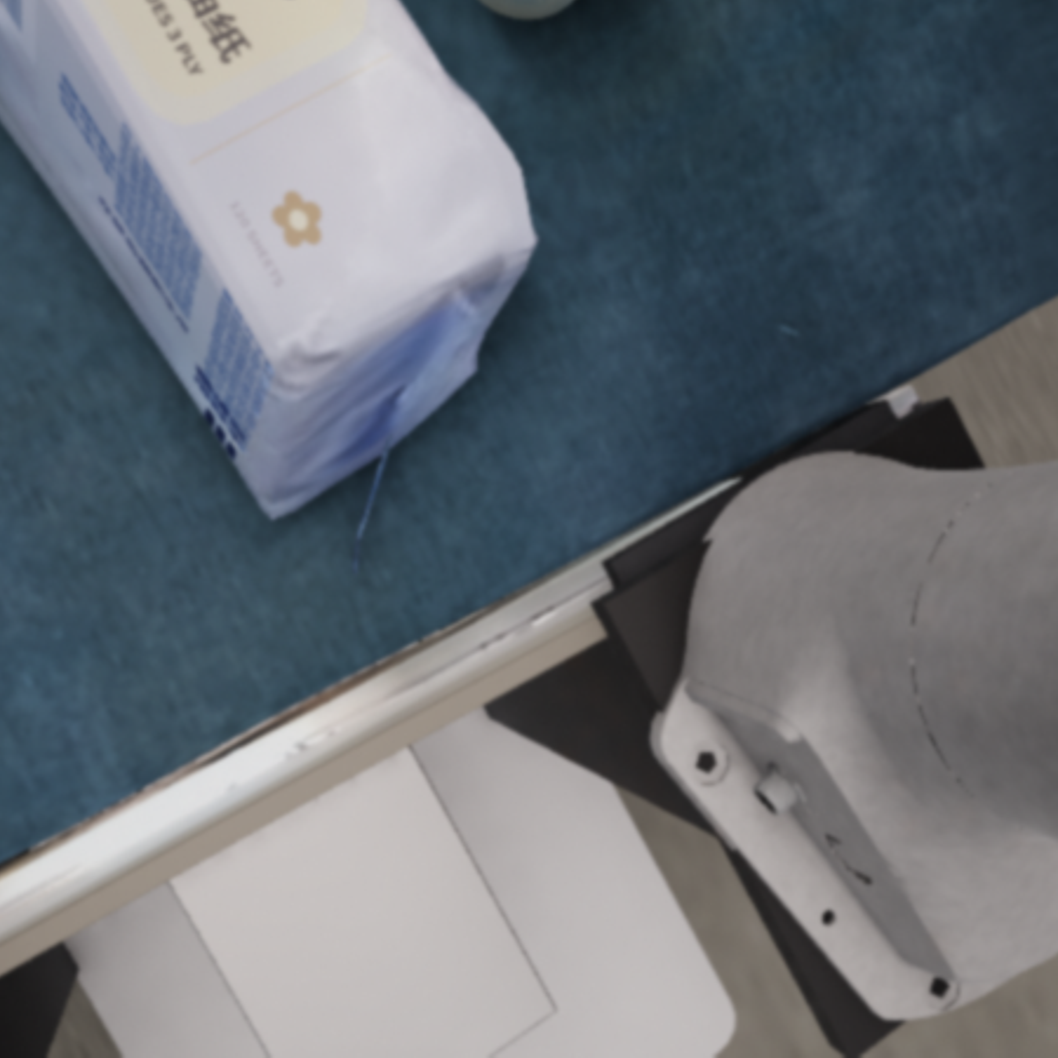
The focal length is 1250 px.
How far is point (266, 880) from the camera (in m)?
0.465
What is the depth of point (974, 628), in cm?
32.2
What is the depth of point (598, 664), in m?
0.593
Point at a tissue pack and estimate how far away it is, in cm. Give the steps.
Location: (290, 266)
Edge pixels: (107, 272), (429, 46)
Apparent size = √((429 - 107)² + (272 - 46)²) = 393 px
Physical size ≈ 13.6 cm
Distance from the camera = focal length × physical size / apparent size = 1250 × 13.6 / 393 = 43.3 cm
